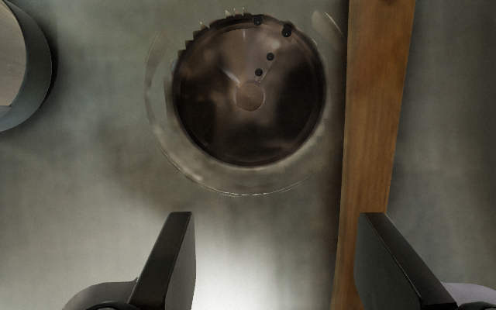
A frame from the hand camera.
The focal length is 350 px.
How do I reposition the tool tip sideways and up or down so it's aimed at pixel (x=308, y=28), in centimetres?
Answer:
2.6 right and 6.3 up
Is the gap between the fingertips and pixel (x=210, y=72) smaller than 6.1 centimetres?
Answer:
No.
how far left-right is pixel (x=12, y=101) relative to the hand
Report lengths in centimetres.
Answer:
12.2 left
